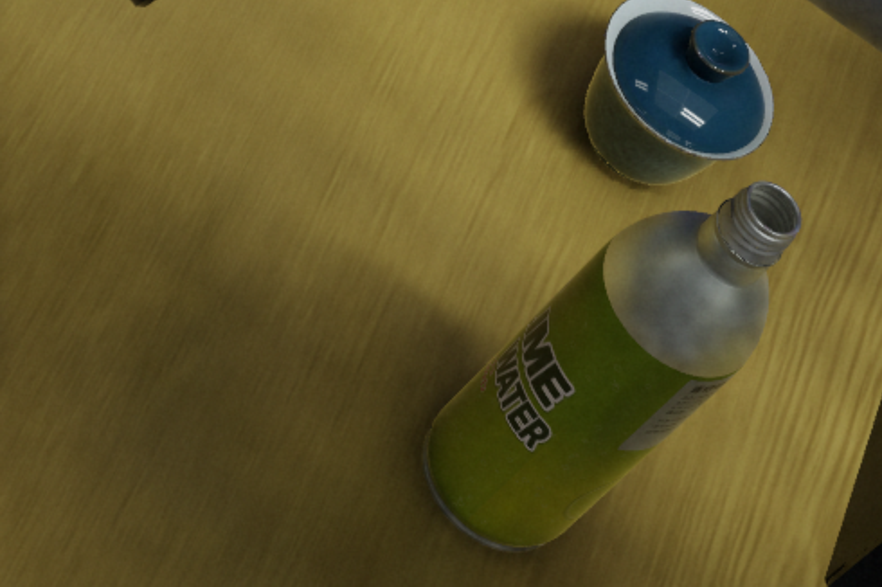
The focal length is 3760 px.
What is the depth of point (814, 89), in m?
1.669
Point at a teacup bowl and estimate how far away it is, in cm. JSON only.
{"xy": [618, 150], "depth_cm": 154.8}
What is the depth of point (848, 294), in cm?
160.7
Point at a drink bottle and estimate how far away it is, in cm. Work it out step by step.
Location: (575, 434)
Opposite edges: (556, 294), (683, 422)
Span in pixels = √((683 − 556)² + (422 − 294)²) = 180 px
Actual span ≈ 6.5 cm
Distance from the camera = focal length × actual span ÷ span in pixels = 3760 × 6.5 ÷ 180 = 135.8 cm
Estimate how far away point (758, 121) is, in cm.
155.5
